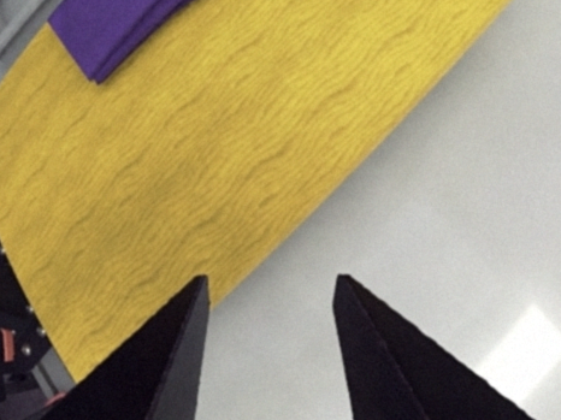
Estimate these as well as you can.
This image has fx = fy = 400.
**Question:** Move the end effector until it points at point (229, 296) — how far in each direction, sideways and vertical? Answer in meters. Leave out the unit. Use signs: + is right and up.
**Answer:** (-0.026, -0.187)

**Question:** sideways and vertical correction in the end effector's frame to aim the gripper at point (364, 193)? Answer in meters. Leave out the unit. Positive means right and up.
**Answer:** (0.094, -0.091)

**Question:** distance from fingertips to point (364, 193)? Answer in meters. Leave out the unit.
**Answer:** 0.258

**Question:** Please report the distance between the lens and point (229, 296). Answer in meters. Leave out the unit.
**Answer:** 0.368

